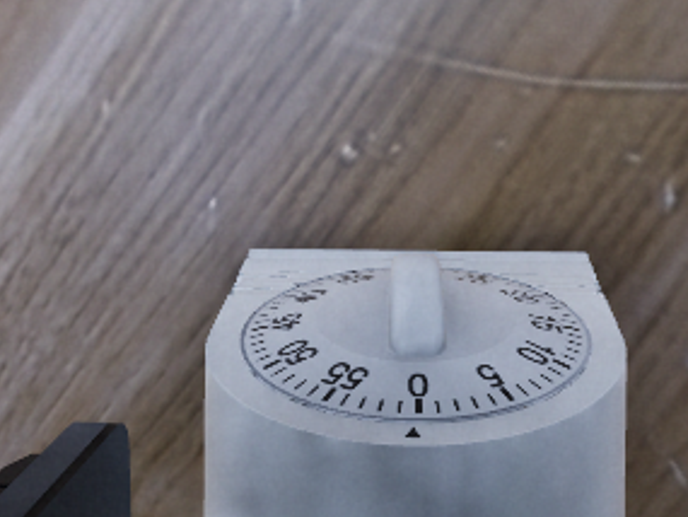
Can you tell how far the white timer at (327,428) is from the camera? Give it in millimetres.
Around 157 mm.
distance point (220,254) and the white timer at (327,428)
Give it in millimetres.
Around 89 mm.
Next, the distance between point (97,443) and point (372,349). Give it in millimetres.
Around 53 mm.
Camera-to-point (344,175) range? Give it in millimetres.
Around 232 mm.
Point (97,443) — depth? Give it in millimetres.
Around 138 mm.
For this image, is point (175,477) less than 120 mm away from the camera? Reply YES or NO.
NO.
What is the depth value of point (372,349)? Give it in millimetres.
Around 174 mm.
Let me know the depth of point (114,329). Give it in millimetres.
Around 243 mm.
